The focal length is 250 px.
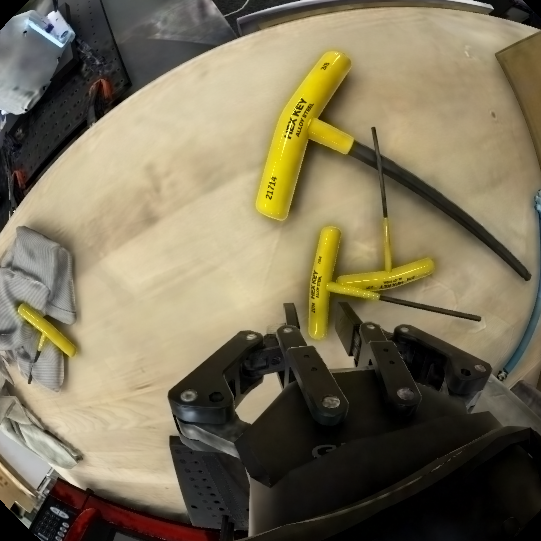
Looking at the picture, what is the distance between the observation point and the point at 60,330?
0.629ft

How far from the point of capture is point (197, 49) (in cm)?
22.6

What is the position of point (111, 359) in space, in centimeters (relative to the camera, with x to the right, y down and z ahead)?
(-15.3, 8.6, 19.7)

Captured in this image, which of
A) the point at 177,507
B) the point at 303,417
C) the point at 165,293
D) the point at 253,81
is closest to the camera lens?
the point at 303,417

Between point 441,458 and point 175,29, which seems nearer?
point 441,458

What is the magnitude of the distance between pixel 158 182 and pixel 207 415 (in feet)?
0.51

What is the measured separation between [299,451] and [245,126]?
177 mm

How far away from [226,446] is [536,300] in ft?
1.17

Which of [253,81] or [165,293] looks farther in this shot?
[165,293]

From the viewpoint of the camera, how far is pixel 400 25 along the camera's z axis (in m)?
0.12

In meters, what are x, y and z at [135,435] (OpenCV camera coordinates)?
(-0.163, 0.199, 0.225)

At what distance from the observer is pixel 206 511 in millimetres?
214

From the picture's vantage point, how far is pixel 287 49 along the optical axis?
134mm

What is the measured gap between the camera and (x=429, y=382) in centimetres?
9.9

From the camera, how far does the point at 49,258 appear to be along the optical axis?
15.3cm

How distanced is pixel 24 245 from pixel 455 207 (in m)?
0.36

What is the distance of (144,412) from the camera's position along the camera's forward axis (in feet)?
0.70
